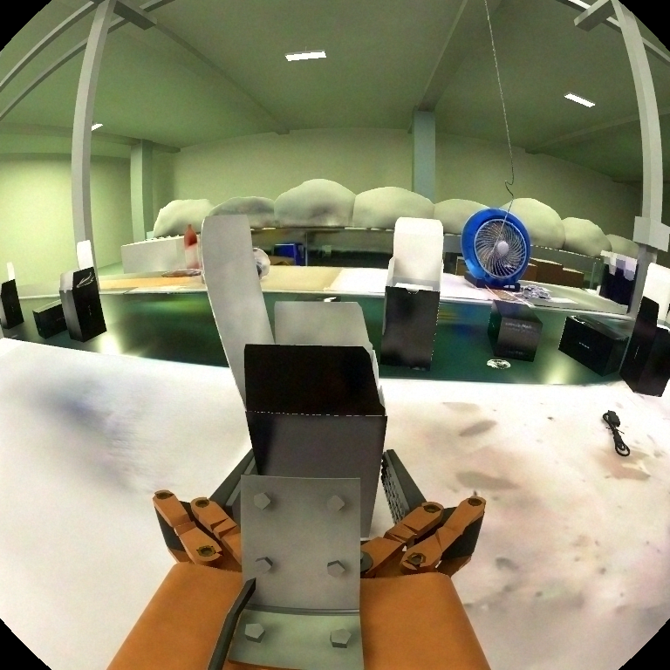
1. Pick the farther one: the closed black box seen at <518, 336> or the blue desk fan seen at <475, 244>.
the blue desk fan
2. Pick the farther one: point <372, 431> or point <236, 532>.
point <372, 431>
3. Pick the farther one: point <200, 327> or point <206, 543>.
point <200, 327>
4. Pick the farther one: point <505, 212> or point <322, 311>.
point <505, 212>
5. Guess how far point <201, 297> is from the lens.
approx. 77 centimeters
